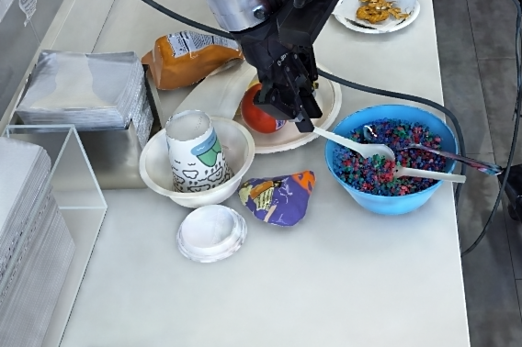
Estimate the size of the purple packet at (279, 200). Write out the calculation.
True size ≈ 8.6 cm
Edges: (245, 206), (309, 196)
Apparent size = sqrt((309 - 245)^2 + (206 - 196)^2) = 65 px
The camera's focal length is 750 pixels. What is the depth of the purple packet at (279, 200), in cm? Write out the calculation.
Distance = focal length * true size / apparent size = 750 * 8.6 / 65 = 99.2 cm
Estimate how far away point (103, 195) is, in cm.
105.0
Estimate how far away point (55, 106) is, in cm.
98.3
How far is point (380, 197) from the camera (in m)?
0.933
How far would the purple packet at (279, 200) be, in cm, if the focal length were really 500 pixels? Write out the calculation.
Distance = focal length * true size / apparent size = 500 * 8.6 / 65 = 66.2 cm
